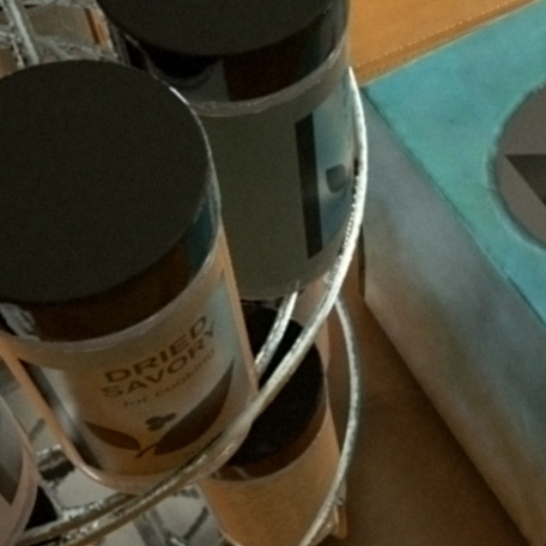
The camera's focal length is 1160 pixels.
Question: Is the spot at pixel 410,532 less than 91 centimetres from the camera?
Answer: Yes.

Question: whether the spot at pixel 481,437 is farther from the viewer than the spot at pixel 341,138
Answer: Yes.

Question: Determine whether the spot at pixel 135,104 is positioned at a distance of less than 41 centimetres from the camera.
Answer: Yes.

Question: Check whether the spot at pixel 474,298 lies at a greater depth than the spot at pixel 386,252.
Answer: No.

Question: the camera and the spot at pixel 163,402 less than 11 centimetres apart?
Answer: No.

